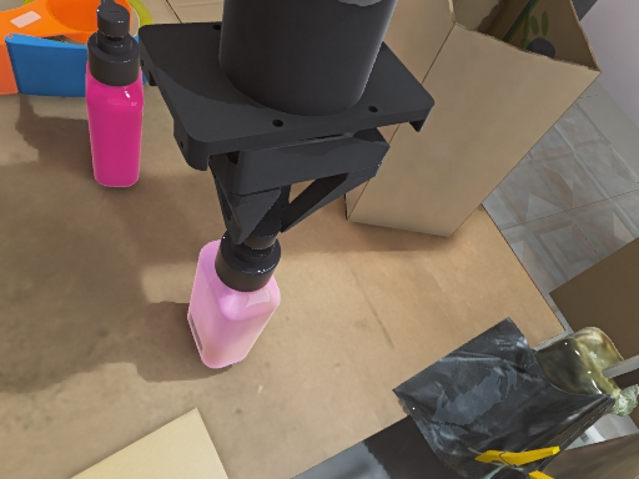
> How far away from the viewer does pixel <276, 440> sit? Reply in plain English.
Depth: 38.0 centimeters.
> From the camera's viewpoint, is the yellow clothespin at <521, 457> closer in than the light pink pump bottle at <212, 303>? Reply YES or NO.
NO
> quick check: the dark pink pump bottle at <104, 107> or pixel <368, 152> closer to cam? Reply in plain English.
I'd say pixel <368, 152>.
